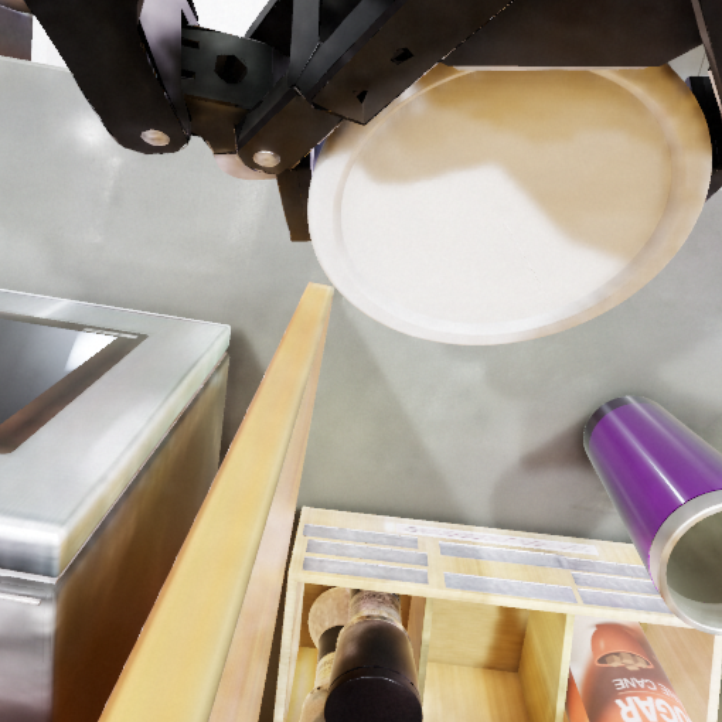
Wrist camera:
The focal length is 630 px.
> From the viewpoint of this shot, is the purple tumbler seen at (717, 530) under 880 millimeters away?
yes
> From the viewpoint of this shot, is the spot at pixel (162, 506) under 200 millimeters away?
no
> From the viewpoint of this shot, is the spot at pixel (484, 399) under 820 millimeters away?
yes
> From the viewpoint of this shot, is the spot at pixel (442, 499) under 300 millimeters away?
no
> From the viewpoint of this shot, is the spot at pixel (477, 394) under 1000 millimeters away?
yes
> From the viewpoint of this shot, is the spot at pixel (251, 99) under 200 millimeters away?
yes
